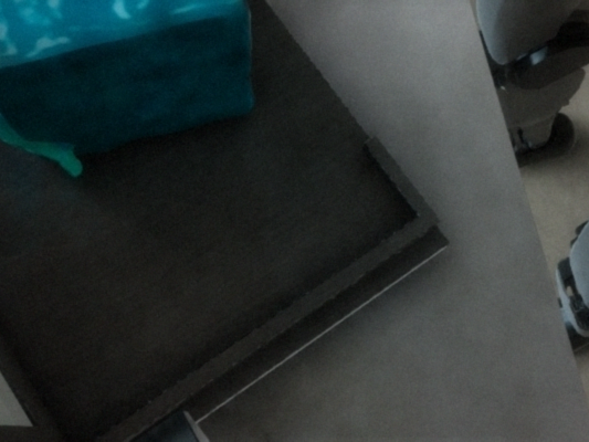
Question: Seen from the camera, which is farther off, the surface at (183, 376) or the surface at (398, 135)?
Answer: The surface at (398, 135)

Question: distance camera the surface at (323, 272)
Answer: 8 inches

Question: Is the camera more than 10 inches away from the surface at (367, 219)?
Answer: No

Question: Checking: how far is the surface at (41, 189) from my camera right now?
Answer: 8 inches

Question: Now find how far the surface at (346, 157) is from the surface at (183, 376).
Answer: 3 inches

